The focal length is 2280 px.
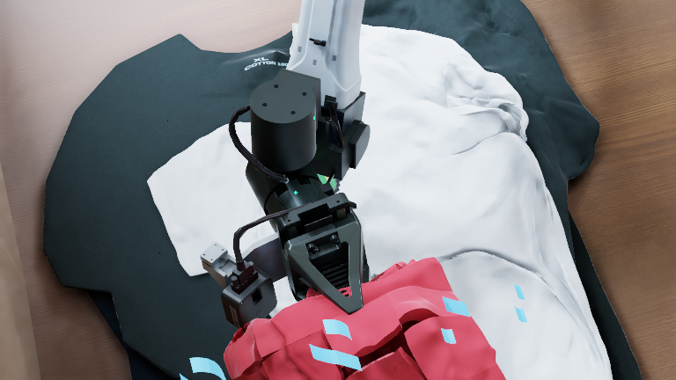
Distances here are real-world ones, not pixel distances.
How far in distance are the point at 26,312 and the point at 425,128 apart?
421 millimetres

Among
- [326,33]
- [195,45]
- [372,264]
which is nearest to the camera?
[326,33]

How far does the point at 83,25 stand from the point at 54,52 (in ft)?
0.136

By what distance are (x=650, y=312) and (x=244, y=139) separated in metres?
0.426

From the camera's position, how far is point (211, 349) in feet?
6.955

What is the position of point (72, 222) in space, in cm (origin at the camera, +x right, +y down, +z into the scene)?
(-25.9, 3.2, 223.1)

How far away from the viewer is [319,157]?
2.046 m

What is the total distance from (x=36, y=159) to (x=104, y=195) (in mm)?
97

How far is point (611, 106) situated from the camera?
2.241 m

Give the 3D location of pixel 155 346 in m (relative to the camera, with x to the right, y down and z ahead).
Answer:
(-0.171, 0.146, 2.138)

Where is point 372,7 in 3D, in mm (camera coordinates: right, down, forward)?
(35, -185, 2311)

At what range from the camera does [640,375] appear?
6.842 ft

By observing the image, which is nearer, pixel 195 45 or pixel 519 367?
pixel 519 367

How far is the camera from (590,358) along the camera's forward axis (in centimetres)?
208.3

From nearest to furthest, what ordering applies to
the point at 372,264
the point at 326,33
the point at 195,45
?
the point at 326,33, the point at 372,264, the point at 195,45

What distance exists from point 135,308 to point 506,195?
1.202 ft

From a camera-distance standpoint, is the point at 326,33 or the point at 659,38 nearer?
the point at 326,33

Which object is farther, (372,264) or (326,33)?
(372,264)

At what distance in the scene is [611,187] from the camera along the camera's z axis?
7.217ft

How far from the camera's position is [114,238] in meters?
2.208

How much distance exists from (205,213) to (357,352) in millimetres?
380

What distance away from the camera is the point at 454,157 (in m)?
2.178

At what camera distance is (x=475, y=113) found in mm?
2176
